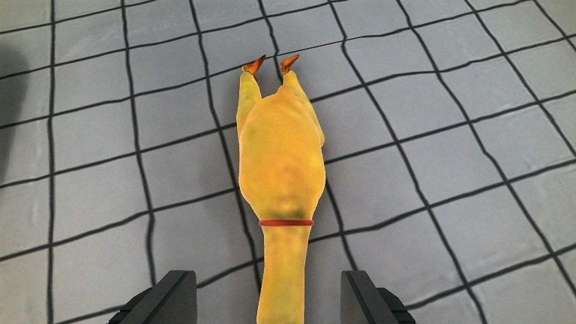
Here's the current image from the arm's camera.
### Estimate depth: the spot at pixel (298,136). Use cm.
11.3 centimetres

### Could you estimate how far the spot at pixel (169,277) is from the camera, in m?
0.074 metres

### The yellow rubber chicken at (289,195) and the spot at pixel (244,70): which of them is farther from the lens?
The spot at pixel (244,70)

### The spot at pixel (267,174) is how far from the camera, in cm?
10.8 centimetres

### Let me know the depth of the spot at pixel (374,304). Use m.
0.062 metres

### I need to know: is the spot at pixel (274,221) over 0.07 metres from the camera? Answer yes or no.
Yes

